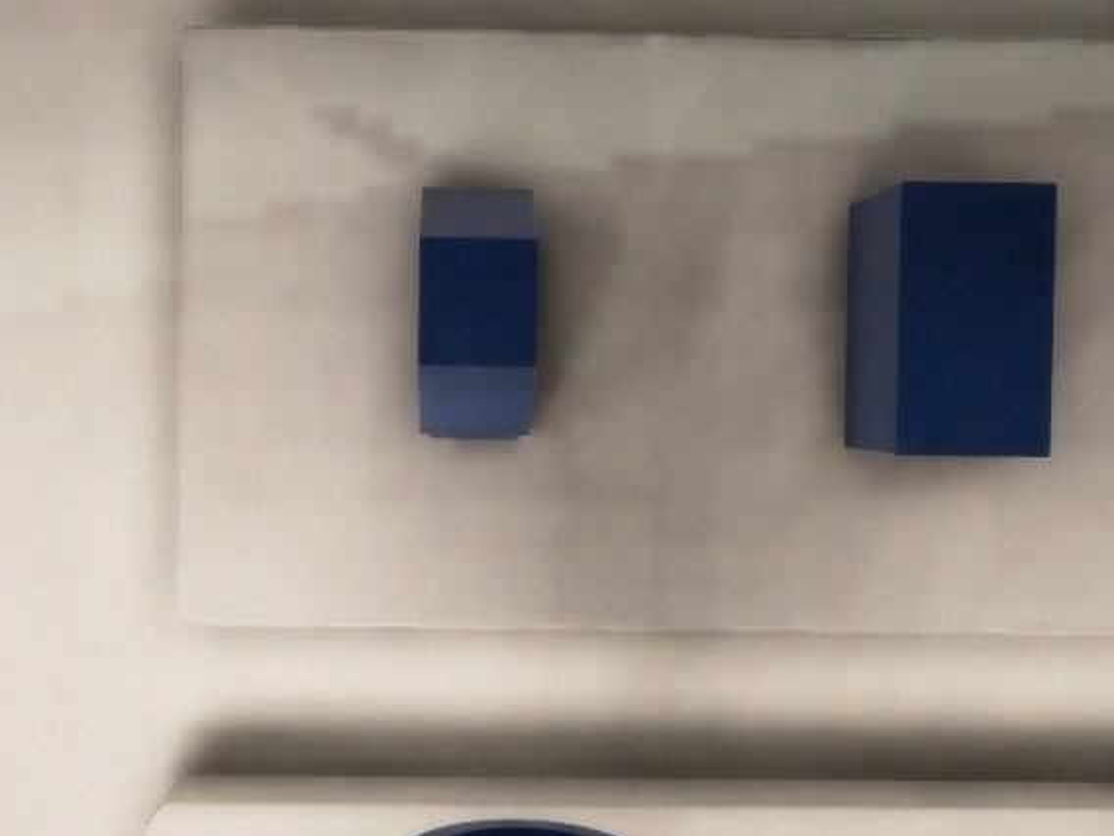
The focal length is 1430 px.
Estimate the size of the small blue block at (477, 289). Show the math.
Actual span ≈ 2.0 cm
Edge pixels: (477, 188), (477, 435)
Apparent span = 435 - 188 = 247 px
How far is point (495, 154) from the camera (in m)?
0.12
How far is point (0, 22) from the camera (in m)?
0.13
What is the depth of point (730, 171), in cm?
12.0
